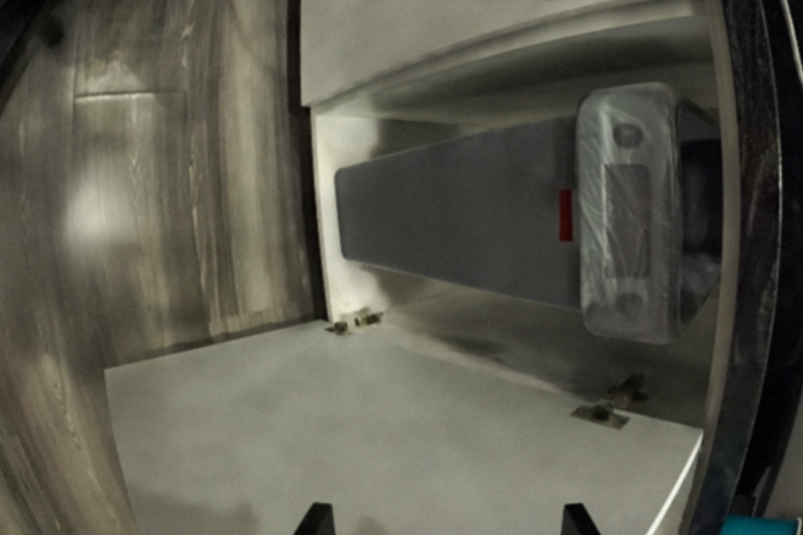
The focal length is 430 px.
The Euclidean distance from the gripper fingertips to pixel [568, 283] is 14.6 inches.
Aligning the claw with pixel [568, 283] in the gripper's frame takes 5.4 inches to the right and 3.3 inches up.
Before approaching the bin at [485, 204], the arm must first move 1.8 inches to the right and 7.3 inches up.
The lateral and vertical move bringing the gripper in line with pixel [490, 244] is 2.1 inches to the right and 5.3 inches up.
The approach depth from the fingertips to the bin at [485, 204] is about 15.8 inches.
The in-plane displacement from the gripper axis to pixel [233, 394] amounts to 10.9 inches to the left and 2.3 inches down.
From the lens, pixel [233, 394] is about 19.4 inches away.
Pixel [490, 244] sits 22.2 inches from the camera.
